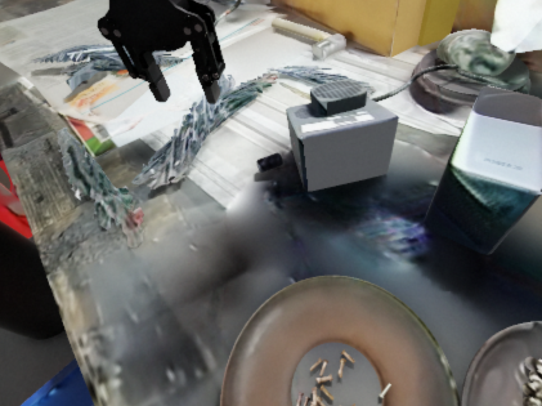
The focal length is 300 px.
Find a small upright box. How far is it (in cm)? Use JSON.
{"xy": [469, 215], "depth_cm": 18.8}
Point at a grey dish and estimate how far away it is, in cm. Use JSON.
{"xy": [505, 362], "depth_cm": 15.5}
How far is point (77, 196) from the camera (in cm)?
26.8
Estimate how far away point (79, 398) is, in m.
0.266
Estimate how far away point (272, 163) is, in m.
0.261
